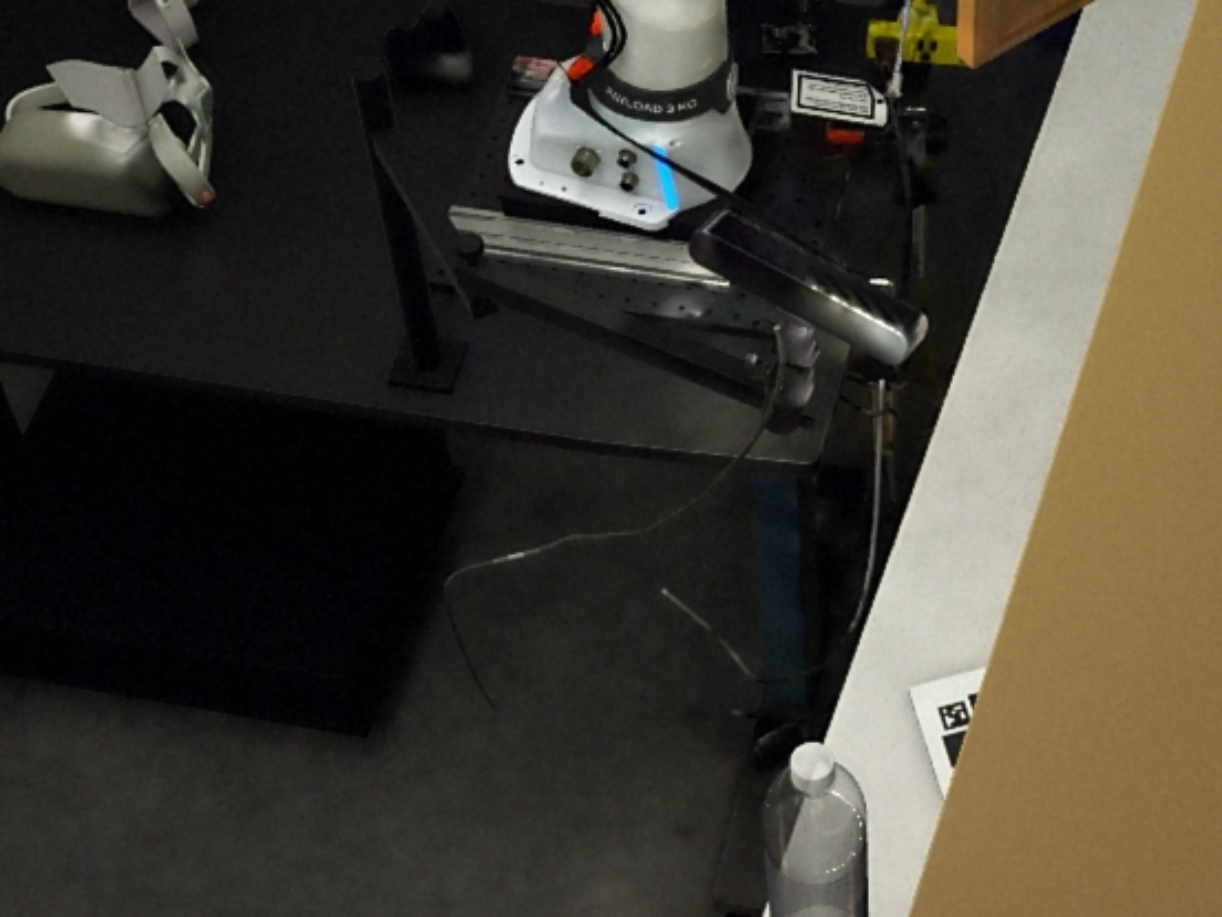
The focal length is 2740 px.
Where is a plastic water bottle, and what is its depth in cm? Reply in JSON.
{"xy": [807, 851], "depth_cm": 185.3}
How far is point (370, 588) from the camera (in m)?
3.096
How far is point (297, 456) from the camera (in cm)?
322.2
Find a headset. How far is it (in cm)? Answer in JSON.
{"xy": [60, 169], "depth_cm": 253.8}
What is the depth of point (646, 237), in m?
2.512
